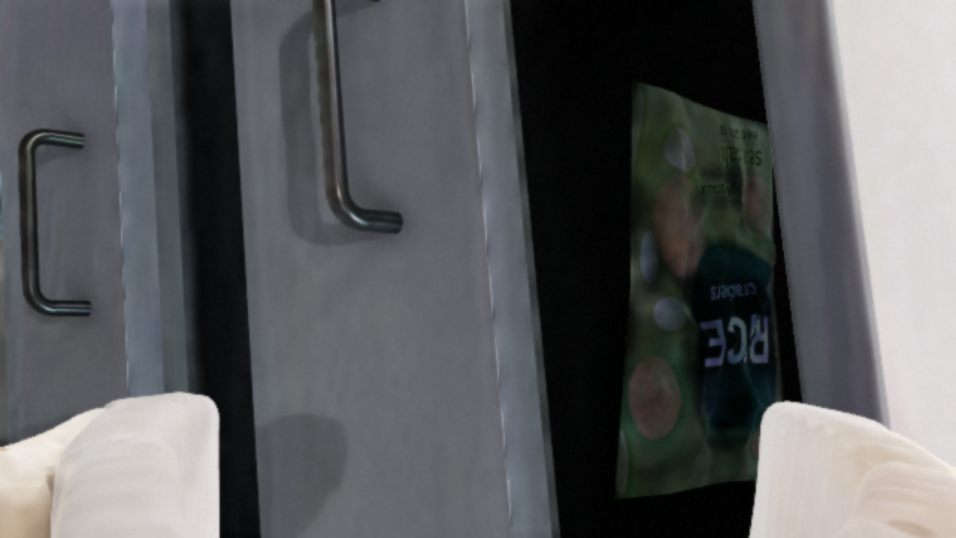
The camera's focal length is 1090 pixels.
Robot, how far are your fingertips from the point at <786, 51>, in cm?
About 15.2 centimeters from the point at <786, 51>.
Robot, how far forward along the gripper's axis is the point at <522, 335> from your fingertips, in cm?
Roughly 21.1 centimeters ahead of the tips.
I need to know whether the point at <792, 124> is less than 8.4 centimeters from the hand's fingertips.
No
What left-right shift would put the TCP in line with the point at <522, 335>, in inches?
Estimate: 0.5 inches to the right.
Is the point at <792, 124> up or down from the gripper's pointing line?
Move the gripper up.
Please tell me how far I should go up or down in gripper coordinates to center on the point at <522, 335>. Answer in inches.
You'd move 1.2 inches down.
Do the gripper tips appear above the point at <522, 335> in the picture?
No.
